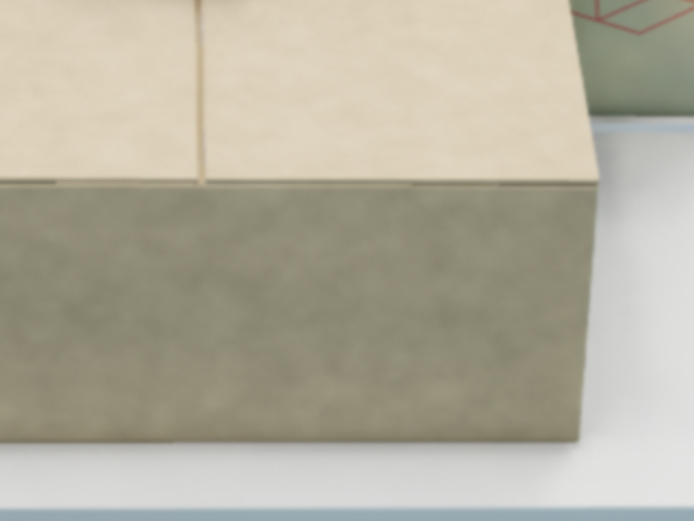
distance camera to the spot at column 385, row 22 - 9 feet
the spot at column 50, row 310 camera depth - 8 feet
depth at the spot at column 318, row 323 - 8 feet
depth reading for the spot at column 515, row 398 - 9 feet
